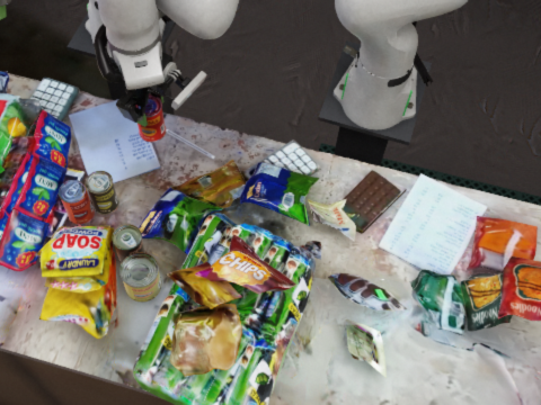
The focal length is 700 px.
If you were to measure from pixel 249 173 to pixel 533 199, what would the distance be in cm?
151.8

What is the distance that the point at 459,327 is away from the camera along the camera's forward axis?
1.316 meters

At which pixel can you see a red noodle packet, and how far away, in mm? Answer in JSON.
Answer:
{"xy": [530, 293], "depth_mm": 1259}

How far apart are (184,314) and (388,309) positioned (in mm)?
374

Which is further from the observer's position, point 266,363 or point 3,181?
point 3,181

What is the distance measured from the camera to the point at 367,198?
1.465m

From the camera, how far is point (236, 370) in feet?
3.929

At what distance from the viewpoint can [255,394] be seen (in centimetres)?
117.7

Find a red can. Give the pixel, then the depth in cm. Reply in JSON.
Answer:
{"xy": [158, 124], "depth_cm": 135.6}

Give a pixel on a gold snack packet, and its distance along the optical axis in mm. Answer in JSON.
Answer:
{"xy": [197, 353], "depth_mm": 1162}

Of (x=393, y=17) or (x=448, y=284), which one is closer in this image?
(x=393, y=17)

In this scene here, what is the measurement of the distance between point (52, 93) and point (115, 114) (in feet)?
0.492

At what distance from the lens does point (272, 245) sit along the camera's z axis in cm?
131.6

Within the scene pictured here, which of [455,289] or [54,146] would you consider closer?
[455,289]

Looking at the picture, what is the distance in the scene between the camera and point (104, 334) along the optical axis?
1.267 m

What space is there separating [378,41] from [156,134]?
0.461 metres

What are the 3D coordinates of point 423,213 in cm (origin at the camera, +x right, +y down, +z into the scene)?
(31.7, 2.2, 146.3)

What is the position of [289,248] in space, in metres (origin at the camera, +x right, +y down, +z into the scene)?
(0.035, 0.085, 1.313)

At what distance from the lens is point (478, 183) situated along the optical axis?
263.0 cm

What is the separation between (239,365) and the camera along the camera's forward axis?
1202mm
